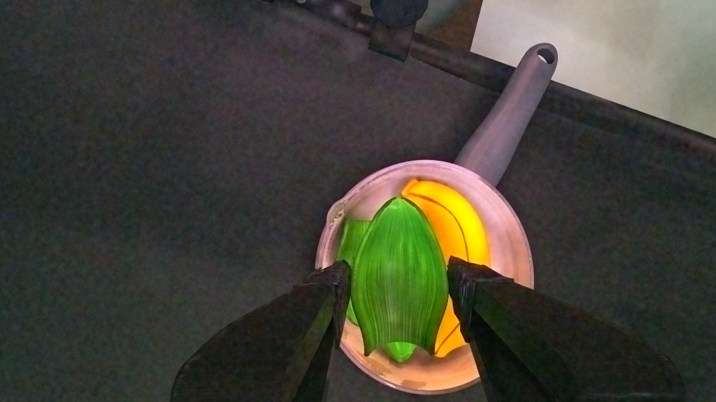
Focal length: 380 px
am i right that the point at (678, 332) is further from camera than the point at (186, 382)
yes
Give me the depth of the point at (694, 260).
approx. 250 mm
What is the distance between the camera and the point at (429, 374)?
approx. 199 mm
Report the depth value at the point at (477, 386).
approx. 222 mm
